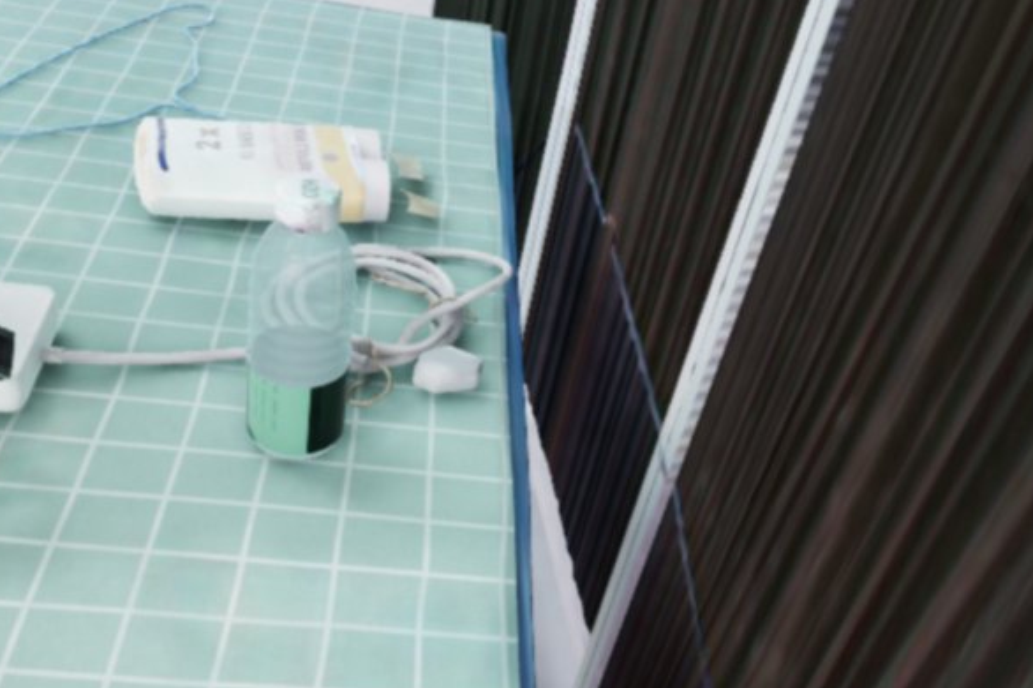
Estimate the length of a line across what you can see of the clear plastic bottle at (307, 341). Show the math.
Physical size ≈ 5.5 cm
Edge pixels: (248, 337), (350, 345)
Size in the image = sqrt((350 - 248)^2 + (345 - 337)^2) = 102 px
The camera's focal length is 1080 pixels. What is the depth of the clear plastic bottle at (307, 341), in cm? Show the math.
Distance = focal length * physical size / size in the image = 1080 * 5.5 / 102 = 58.2 cm
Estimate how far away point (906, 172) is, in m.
0.58
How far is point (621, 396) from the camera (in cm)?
116.1
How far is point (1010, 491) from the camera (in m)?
0.43
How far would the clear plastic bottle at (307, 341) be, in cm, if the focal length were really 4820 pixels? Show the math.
Distance = focal length * physical size / size in the image = 4820 * 5.5 / 102 = 259.9 cm
